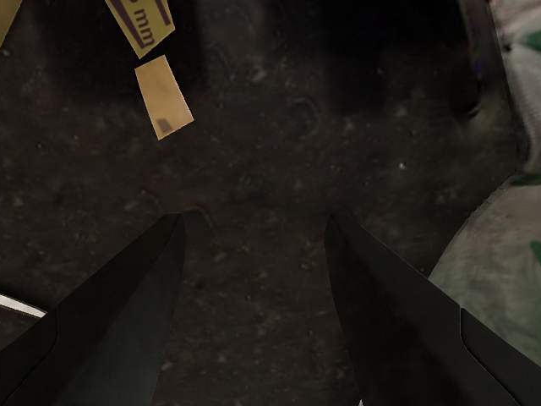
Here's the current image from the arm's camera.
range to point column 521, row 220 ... 10.8 centimetres
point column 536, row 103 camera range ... 8.3 centimetres
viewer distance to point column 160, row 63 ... 11.7 centimetres
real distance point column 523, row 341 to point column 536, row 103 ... 8.4 centimetres
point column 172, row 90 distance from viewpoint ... 11.8 centimetres
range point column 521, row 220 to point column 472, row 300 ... 3.4 centimetres
